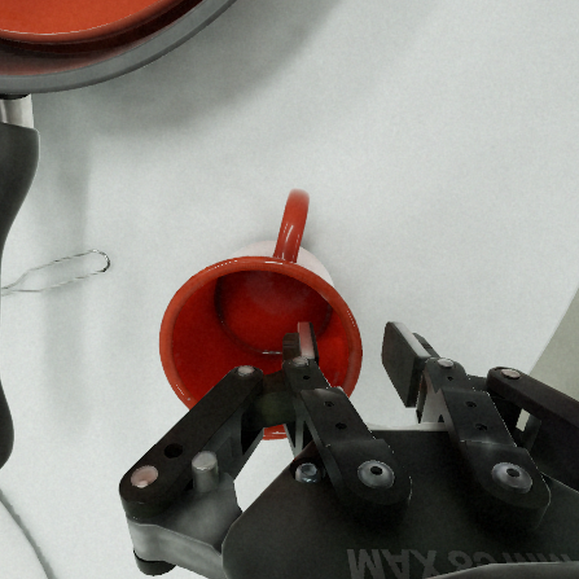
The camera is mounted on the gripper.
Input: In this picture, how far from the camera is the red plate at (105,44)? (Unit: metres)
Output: 0.174 m
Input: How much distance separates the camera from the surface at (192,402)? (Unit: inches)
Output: 6.6 in
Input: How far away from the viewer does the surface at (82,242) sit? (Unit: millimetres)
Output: 231 mm
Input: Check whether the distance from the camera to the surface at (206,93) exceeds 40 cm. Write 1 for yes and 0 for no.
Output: 0
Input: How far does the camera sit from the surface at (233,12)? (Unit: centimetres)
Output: 19.7 cm
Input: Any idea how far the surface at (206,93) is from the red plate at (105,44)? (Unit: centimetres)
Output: 5.0 cm
